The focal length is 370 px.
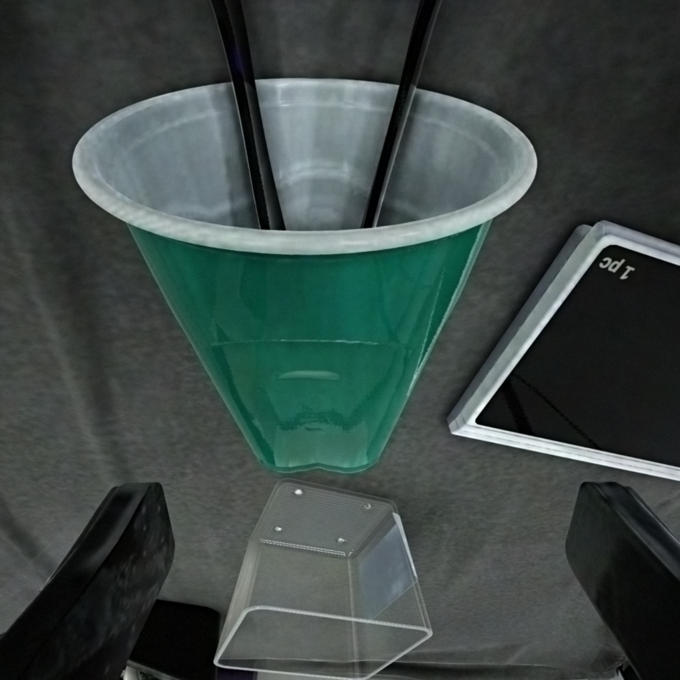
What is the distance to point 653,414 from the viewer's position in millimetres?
187

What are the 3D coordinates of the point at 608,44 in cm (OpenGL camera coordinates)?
(8.3, 9.1, -11.6)

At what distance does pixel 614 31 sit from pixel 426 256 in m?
0.12

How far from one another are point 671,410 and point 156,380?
0.26m

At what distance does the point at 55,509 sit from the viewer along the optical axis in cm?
26.6

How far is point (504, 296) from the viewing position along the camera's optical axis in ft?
0.55

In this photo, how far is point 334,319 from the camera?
7.0cm

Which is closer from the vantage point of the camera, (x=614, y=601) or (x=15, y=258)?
(x=614, y=601)

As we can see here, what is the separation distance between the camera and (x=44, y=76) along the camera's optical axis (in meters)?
0.12

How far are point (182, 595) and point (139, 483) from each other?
1.201ft

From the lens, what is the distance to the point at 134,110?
0.303ft

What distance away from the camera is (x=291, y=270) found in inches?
2.39

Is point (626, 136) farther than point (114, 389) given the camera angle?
No

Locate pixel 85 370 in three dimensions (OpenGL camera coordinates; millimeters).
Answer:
(-127, -15, -187)

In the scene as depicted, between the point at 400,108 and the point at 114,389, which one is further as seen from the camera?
the point at 114,389

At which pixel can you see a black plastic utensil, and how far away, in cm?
(272, 220), 13.2 cm

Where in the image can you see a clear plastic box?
(317, 571)

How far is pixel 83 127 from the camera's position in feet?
0.42

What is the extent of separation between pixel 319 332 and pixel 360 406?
0.04 metres
